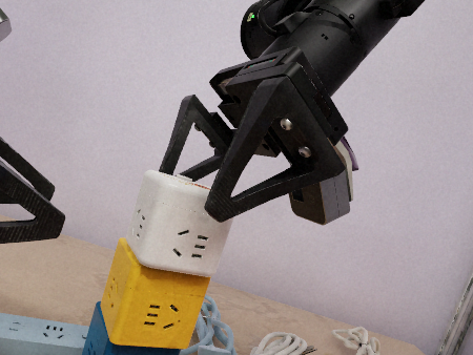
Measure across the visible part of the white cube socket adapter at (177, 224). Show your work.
True span ≈ 6.9 cm
Edge pixels: (133, 212), (226, 238)
Span in pixels = √((226 − 133)² + (238 − 212)²) = 97 px
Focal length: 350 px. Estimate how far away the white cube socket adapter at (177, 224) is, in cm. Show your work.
Distance = focal length × true span ÷ span in pixels = 350 × 6.9 ÷ 97 = 24.9 cm
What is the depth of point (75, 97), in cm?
74.9
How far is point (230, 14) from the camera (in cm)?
70.7
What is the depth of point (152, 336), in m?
0.25
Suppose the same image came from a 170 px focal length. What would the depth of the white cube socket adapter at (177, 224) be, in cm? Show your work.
Distance = focal length × true span ÷ span in pixels = 170 × 6.9 ÷ 97 = 12.1 cm
